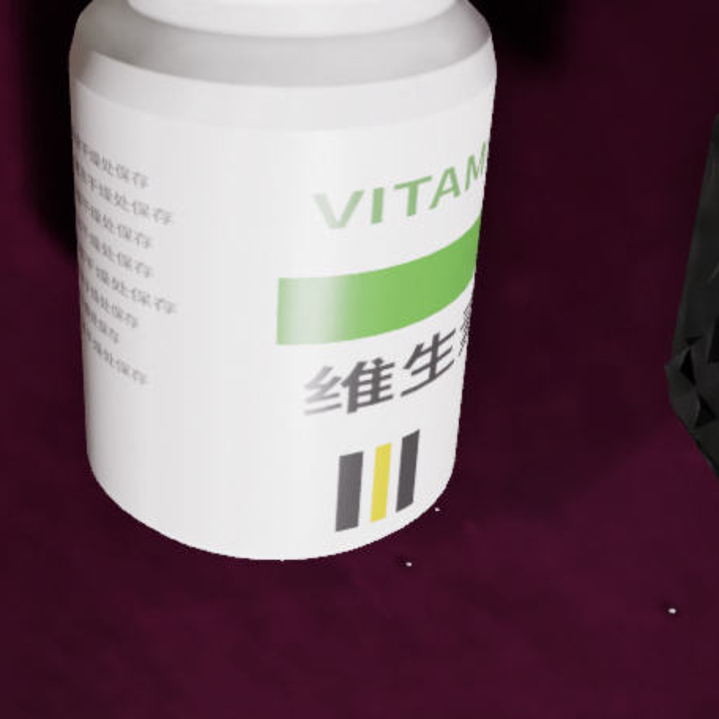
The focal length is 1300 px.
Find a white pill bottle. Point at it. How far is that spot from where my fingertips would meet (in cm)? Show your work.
Where the fingertips would meet: pixel (258, 254), depth: about 9.2 cm
White pill bottle: pixel (249, 287), depth: about 9.5 cm
Forward = object depth - fingertip depth = 9.5 - 9.2 = 0.3 cm
Right of the fingertips: about -0.1 cm
Down from the fingertips: about 0.2 cm
Straight-line distance = sqrt(forward^2 + right^2 + down^2) = sqrt(0.3^2 + (-0.1)^2 + 0.2^2) = 0.4 cm
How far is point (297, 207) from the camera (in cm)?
9.1
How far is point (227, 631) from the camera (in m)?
0.155
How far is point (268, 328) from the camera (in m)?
0.096
